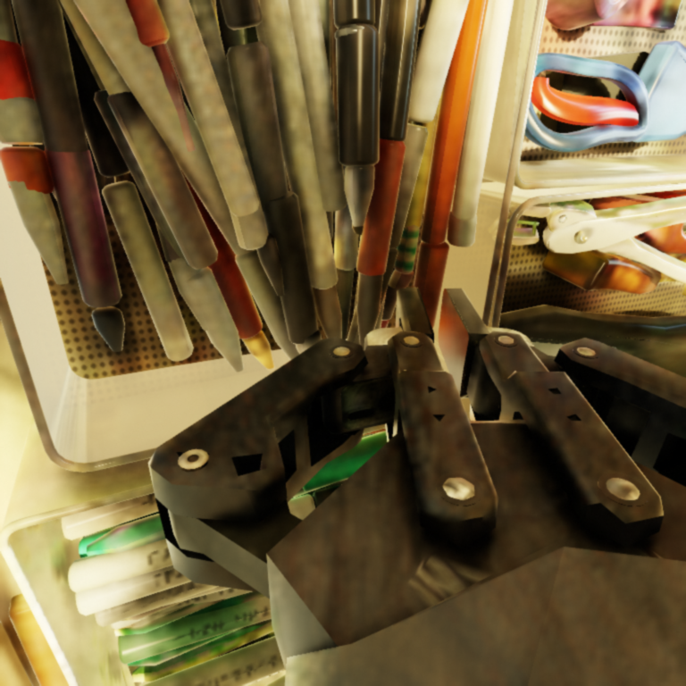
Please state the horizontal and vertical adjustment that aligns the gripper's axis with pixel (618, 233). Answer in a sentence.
In gripper coordinates, pointing the fingers straight at pixel (618, 233) calls for a shift of 0.082 metres right and 0.018 metres up.

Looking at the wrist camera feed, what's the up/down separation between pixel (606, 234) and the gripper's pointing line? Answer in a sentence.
Offset is 0.017 metres up.

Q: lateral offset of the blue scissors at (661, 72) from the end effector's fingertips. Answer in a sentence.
It comes to 0.089 metres right.

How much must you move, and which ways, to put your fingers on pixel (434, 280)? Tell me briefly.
Approximately 0.004 metres right, 0.009 metres up and 0.010 metres forward.

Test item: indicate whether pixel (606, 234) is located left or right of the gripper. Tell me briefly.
From what I can see, right.

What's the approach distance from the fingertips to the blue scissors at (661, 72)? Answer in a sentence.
I'd say 0.051 metres.

